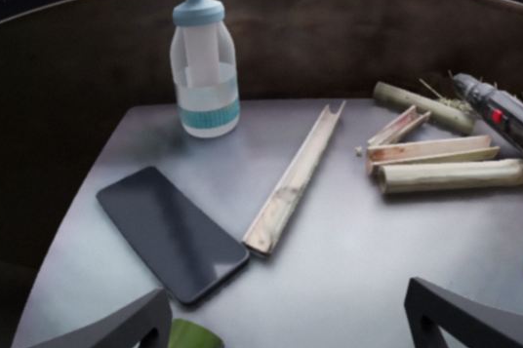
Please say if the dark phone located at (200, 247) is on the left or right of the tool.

left

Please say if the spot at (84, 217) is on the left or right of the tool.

left

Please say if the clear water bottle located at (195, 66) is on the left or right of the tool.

left

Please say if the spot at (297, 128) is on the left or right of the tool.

right

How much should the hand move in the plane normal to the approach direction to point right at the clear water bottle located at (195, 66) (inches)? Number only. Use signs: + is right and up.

(-3.8, 3.0)

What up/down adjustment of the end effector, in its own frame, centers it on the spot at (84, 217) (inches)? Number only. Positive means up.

-3.0

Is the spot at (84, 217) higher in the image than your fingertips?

yes

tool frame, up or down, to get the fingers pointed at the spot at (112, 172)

down

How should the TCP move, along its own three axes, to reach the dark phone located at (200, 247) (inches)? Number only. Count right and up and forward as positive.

(-2.8, -3.1, 5.9)

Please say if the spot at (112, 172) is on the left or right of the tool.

left

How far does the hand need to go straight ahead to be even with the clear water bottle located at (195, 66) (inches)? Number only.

11.0

